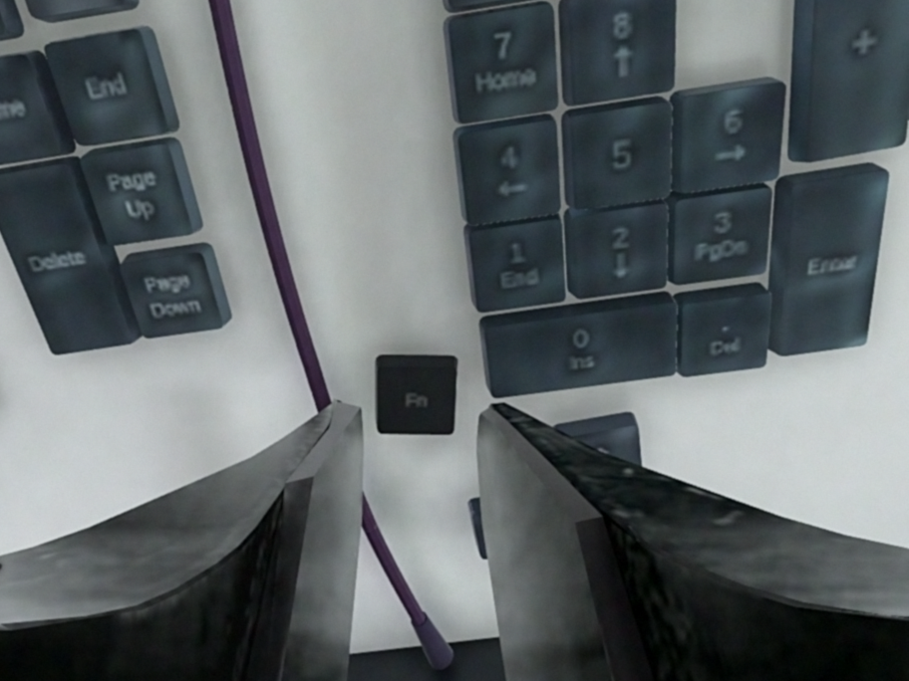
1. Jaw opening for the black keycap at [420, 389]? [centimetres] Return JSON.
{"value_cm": 1.5}
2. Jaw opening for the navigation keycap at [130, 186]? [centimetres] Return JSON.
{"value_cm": 1.6}
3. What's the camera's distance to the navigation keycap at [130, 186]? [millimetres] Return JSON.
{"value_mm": 101}
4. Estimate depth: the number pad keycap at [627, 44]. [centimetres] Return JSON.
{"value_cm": 9.3}
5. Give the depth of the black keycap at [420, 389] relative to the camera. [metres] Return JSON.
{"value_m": 0.115}
